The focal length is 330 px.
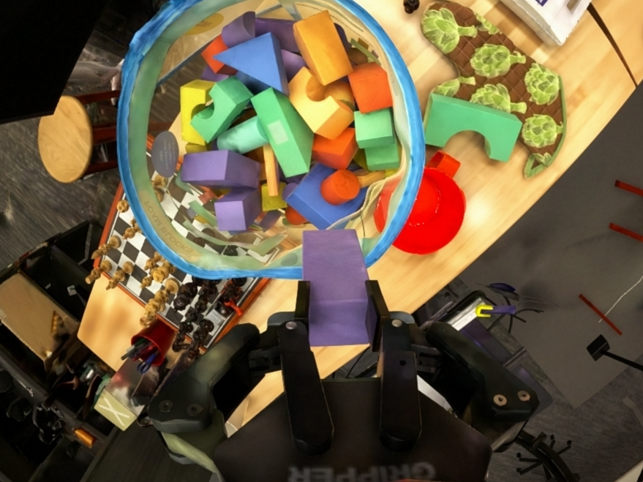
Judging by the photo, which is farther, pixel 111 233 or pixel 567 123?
pixel 111 233

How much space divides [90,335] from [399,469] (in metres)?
1.052

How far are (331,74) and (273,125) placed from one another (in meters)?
0.083

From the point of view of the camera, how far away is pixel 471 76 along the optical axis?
1.444ft

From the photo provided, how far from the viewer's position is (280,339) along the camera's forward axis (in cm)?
12.7

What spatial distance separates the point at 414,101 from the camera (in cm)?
22.8

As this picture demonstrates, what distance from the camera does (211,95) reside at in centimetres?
32.4

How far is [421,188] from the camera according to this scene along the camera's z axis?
21.20 inches

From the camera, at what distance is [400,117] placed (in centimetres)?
26.1

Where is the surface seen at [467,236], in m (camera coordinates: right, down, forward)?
(0.268, -0.010, 0.563)

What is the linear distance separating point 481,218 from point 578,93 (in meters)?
0.314

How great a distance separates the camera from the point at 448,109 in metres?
0.435

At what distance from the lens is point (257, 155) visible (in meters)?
0.443

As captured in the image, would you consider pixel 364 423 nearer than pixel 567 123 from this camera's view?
Yes

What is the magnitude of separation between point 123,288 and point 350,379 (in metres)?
0.752

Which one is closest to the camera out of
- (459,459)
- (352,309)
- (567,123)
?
(459,459)

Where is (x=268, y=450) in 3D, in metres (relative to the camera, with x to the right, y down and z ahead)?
(-0.015, 0.059, 0.079)
